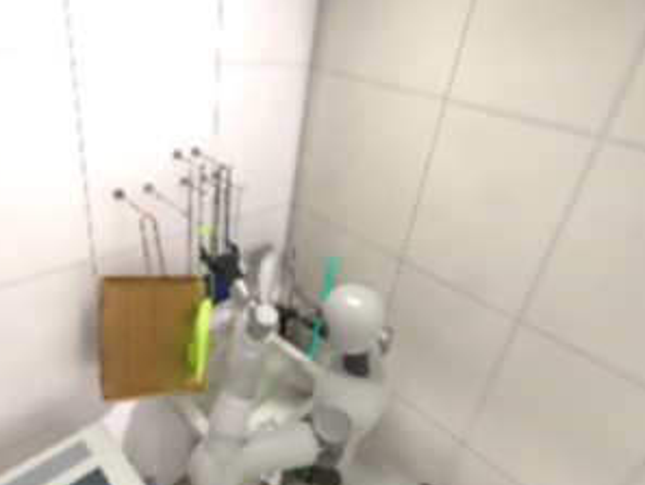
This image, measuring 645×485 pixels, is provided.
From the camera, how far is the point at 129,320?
4.084ft

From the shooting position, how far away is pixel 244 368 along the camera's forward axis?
0.961 m

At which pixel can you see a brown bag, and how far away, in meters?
[133, 342], 1.268 meters

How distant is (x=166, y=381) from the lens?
1.357m

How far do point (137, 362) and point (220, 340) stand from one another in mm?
431

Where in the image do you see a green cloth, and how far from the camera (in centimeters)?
[203, 312], 132.0 centimeters

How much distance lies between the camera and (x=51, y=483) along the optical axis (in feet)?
3.692

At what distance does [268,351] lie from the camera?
1.952 meters

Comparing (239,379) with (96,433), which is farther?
(96,433)

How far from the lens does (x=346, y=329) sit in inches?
44.45

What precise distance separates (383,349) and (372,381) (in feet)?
0.641

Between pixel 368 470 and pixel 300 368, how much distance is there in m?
0.539

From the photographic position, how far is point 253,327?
99.3 cm

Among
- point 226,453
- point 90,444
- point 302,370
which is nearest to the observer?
point 226,453

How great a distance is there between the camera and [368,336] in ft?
3.717

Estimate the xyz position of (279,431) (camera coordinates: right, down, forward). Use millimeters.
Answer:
(-109, 466, 1048)

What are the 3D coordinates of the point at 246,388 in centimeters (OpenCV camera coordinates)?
(-17.5, 33.1, 96.0)

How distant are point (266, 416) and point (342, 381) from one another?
594mm

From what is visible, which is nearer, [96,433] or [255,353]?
[255,353]
